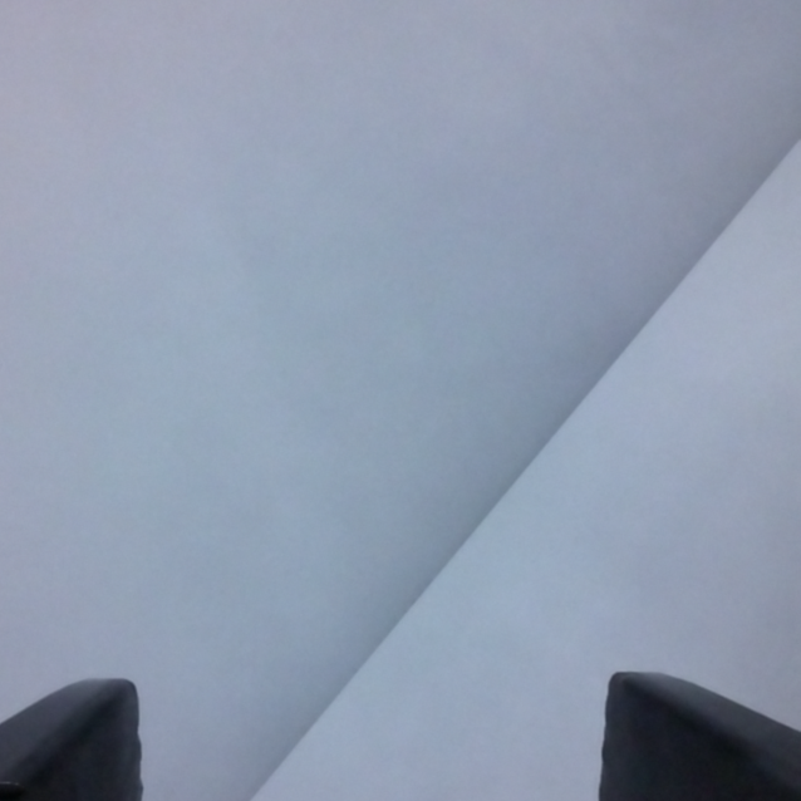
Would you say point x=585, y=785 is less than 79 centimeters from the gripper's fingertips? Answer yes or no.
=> yes
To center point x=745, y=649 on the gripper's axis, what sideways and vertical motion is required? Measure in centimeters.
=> 19 right and 11 down
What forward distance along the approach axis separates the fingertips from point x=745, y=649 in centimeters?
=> 32
